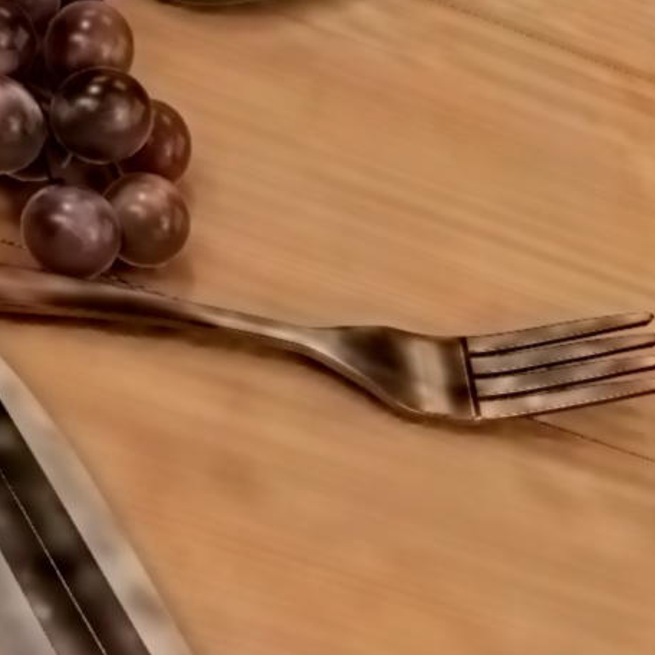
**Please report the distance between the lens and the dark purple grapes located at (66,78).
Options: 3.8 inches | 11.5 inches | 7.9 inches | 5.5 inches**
11.5 inches

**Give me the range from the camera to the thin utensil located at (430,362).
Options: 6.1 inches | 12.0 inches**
12.0 inches

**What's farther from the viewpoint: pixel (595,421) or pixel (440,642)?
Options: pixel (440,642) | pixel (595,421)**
pixel (595,421)

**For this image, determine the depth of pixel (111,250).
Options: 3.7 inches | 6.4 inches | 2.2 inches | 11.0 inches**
11.0 inches

